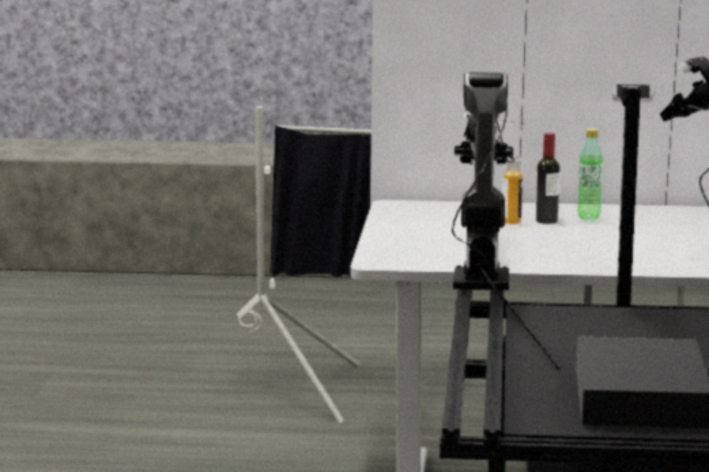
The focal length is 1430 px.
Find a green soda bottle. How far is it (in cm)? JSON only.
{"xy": [587, 210], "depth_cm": 370.7}
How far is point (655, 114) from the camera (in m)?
3.811
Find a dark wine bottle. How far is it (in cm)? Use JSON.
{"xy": [546, 211], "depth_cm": 368.8}
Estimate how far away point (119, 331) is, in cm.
501.4
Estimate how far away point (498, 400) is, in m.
2.589
